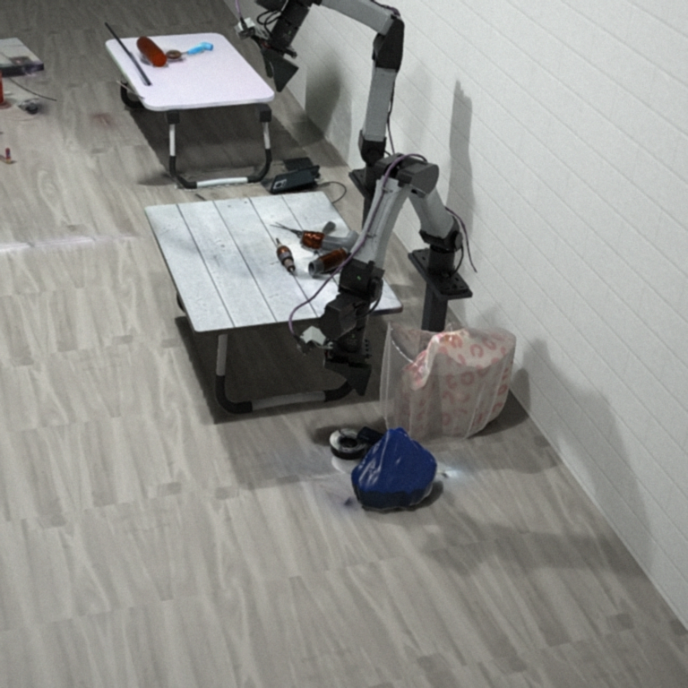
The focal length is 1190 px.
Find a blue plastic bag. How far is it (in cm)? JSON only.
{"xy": [407, 470], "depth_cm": 252.4}
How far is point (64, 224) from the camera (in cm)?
351.2
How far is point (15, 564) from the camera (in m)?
2.327
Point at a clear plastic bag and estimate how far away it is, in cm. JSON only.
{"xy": [455, 371], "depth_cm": 260.3}
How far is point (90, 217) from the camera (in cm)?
356.0
